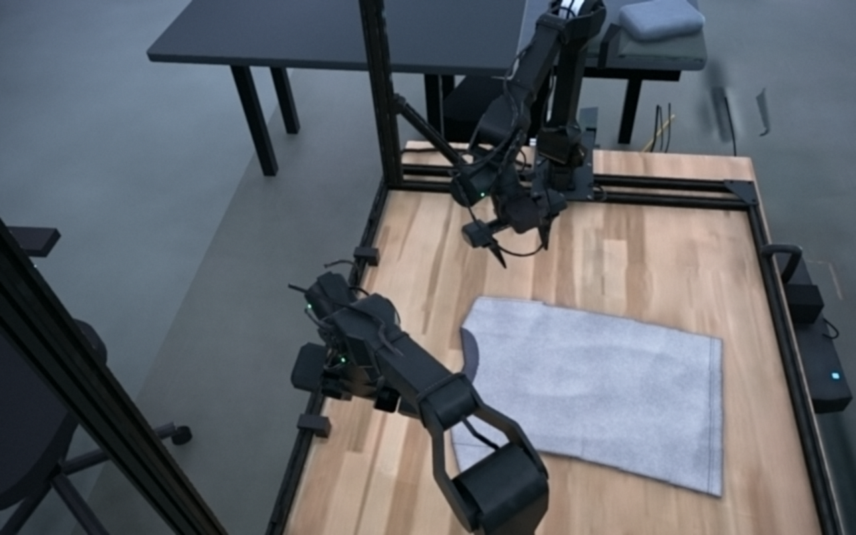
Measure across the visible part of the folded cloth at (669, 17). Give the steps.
True size ≈ 20.3 cm
Edges: (623, 25), (698, 12)
Apparent size = √((698 - 623)² + (25 - 12)²) = 76 px
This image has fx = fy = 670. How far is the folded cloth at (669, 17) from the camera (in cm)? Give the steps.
Depth = focal length × true size / apparent size = 670 × 20.3 / 76 = 179.0 cm
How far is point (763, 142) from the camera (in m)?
2.664
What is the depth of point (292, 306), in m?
2.228
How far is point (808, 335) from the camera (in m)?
1.248
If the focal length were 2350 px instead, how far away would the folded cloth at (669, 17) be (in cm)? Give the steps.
Depth = focal length × true size / apparent size = 2350 × 20.3 / 76 = 627.7 cm
